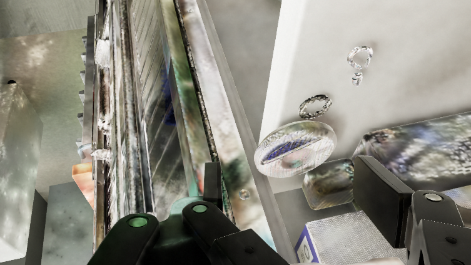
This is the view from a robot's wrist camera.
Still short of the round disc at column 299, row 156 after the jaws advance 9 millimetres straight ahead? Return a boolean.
True
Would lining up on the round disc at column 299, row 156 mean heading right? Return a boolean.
True
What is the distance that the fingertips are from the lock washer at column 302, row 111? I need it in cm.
3.1 centimetres.
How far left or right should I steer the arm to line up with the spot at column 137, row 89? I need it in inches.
4.9 inches to the left.
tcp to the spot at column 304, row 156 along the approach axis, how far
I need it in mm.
24 millimetres.
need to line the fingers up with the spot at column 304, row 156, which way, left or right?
Right.
